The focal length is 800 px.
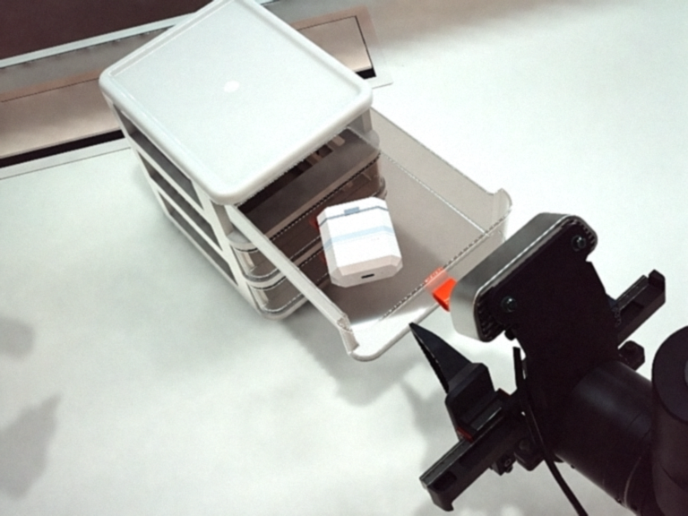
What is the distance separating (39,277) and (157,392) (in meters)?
0.16

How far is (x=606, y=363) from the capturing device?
0.39 m

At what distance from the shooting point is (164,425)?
1.916 feet

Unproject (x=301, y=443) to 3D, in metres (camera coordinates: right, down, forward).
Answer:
(-0.030, 0.131, 0.563)

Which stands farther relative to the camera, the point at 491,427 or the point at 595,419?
the point at 491,427

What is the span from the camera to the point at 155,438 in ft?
1.90

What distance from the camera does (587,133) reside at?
684mm

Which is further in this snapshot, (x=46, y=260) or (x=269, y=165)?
(x=46, y=260)

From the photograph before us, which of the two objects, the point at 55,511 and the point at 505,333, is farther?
the point at 55,511

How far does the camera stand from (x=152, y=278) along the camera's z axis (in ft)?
2.16

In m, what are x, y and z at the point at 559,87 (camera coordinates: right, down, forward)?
(0.194, -0.154, 0.718)

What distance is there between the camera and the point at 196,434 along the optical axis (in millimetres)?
577

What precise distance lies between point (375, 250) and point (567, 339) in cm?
15.4

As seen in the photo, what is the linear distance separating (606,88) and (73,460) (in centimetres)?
54.0

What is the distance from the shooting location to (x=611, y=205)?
64.1cm

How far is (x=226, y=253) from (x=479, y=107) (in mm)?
282

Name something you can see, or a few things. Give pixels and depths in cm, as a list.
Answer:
- white earphone case [348,257]: 48.7 cm

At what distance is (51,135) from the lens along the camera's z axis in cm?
76.4
